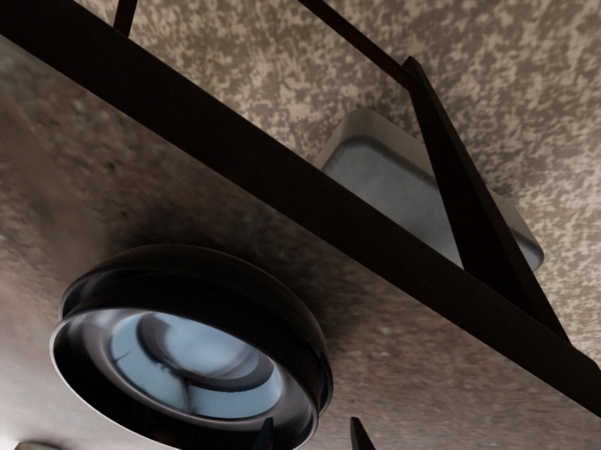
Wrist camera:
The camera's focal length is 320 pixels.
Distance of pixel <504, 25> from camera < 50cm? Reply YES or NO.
NO
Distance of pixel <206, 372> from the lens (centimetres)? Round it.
14
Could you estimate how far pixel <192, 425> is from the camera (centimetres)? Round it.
15
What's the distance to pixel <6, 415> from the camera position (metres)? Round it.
0.28
